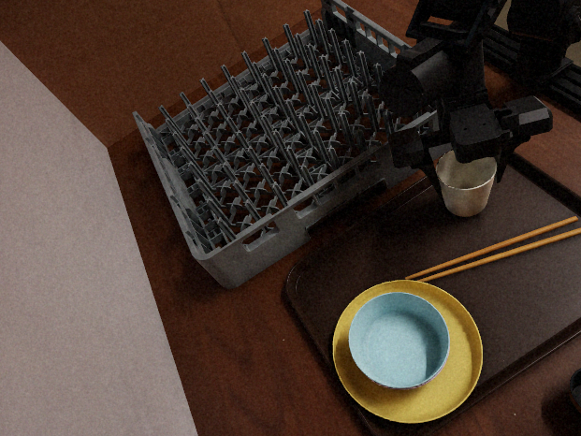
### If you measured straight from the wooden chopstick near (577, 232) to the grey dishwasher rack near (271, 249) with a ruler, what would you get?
approximately 423 millimetres

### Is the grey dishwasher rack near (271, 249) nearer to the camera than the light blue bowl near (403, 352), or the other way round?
the light blue bowl

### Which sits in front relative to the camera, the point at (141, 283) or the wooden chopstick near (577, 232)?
the wooden chopstick near (577, 232)

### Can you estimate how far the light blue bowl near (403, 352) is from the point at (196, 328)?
approximately 334 millimetres

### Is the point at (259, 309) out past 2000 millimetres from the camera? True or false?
false

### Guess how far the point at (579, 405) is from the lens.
approximately 445 millimetres

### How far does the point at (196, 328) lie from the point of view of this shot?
approximately 694 millimetres

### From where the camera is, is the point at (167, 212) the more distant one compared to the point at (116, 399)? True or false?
true

